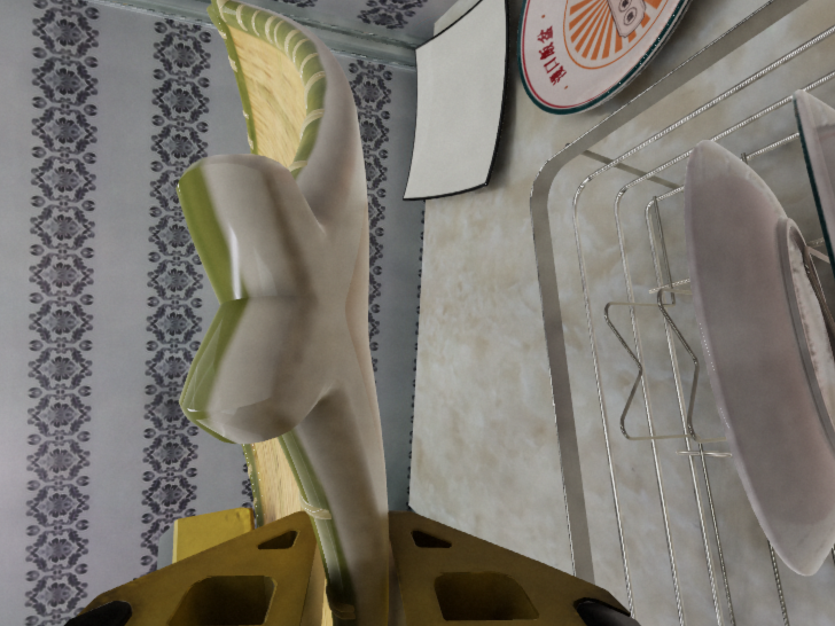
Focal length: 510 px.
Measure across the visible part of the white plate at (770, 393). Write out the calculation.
Real size ≈ 15.9 cm
Edges: (718, 144), (823, 562)
Size in pixels = √((823 - 718)² + (562 - 144)²) = 431 px
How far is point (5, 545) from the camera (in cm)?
64.3
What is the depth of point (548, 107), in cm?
45.0
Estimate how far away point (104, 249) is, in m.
0.661
